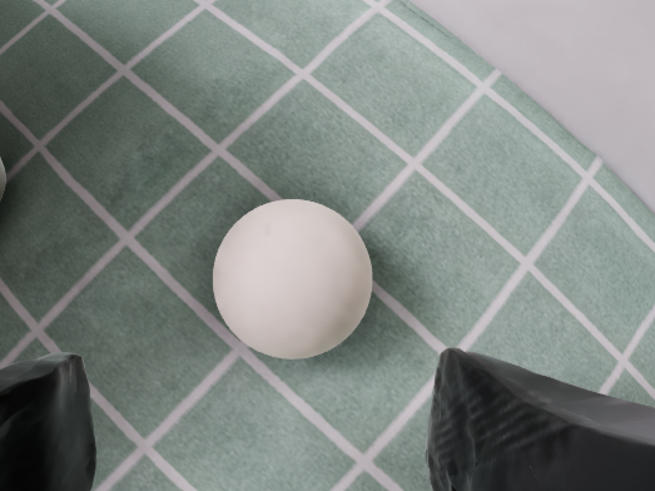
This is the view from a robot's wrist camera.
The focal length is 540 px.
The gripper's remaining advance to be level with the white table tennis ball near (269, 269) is 4 centimeters.
